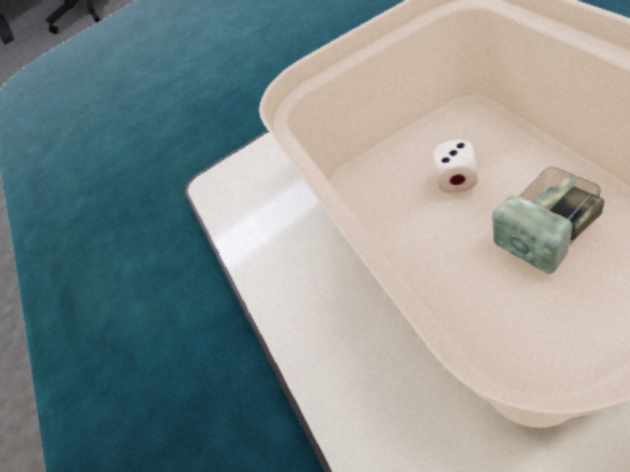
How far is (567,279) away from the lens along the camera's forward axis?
0.543 feet

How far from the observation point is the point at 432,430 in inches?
5.94

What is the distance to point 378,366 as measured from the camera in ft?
0.56

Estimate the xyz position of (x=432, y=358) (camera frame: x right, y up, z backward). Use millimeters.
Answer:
(43, -45, -165)

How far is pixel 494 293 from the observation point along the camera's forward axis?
0.17m

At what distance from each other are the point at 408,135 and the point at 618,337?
136mm

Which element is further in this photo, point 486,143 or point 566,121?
point 486,143

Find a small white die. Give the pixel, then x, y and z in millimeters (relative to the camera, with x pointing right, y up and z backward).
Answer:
(453, 160), at (58, 32, -192)

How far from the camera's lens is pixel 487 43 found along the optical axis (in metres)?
0.21

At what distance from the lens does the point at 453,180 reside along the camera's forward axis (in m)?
0.20

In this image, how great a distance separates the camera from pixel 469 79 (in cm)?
23.3

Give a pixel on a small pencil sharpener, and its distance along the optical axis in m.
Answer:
[520,218], 0.160 m

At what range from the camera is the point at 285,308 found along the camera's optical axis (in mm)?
200

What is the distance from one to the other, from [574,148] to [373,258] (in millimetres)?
118

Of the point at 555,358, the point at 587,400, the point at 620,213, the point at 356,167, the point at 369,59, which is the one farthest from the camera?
the point at 356,167

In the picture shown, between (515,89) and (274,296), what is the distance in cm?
14.7

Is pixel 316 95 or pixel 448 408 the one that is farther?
pixel 316 95

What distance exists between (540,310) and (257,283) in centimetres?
11.9

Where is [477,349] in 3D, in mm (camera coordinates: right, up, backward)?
(58, -40, -161)
